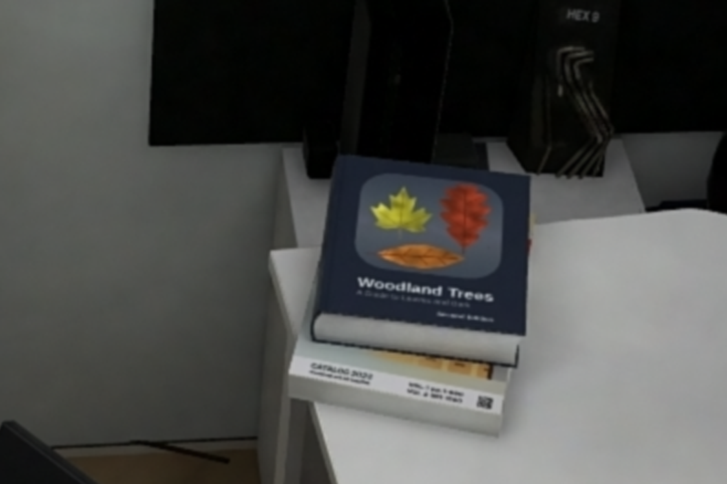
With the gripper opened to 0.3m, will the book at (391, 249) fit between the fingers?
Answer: Yep
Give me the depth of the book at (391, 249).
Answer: Approximately 2.48m
